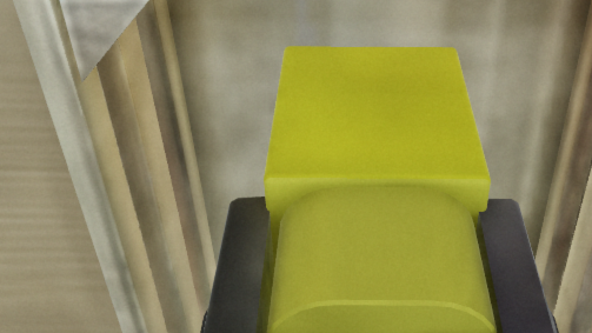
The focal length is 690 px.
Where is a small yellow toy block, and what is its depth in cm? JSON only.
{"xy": [365, 158], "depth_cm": 9.6}
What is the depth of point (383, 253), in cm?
8.3
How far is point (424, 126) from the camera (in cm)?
10.2
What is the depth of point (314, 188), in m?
0.093
